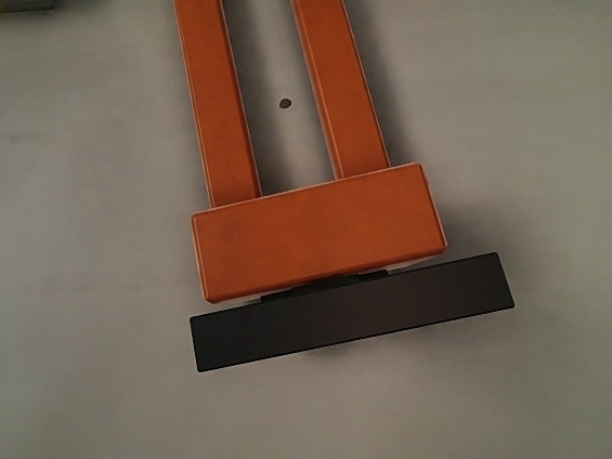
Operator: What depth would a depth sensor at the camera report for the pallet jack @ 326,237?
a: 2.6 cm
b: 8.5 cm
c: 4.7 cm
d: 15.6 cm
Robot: b: 8.5 cm
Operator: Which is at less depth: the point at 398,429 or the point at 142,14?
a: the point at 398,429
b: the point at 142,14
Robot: a: the point at 398,429
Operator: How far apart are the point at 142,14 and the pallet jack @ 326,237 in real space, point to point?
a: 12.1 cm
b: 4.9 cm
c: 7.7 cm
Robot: a: 12.1 cm
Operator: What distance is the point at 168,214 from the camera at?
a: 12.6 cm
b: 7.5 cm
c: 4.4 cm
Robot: a: 12.6 cm
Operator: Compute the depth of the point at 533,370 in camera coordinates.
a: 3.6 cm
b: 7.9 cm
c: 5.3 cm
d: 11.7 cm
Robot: d: 11.7 cm
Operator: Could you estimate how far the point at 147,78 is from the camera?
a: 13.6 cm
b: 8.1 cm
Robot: a: 13.6 cm
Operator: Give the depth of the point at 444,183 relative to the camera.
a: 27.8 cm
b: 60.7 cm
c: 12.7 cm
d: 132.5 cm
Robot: c: 12.7 cm
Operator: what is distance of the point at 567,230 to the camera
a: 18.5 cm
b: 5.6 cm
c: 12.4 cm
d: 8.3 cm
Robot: c: 12.4 cm
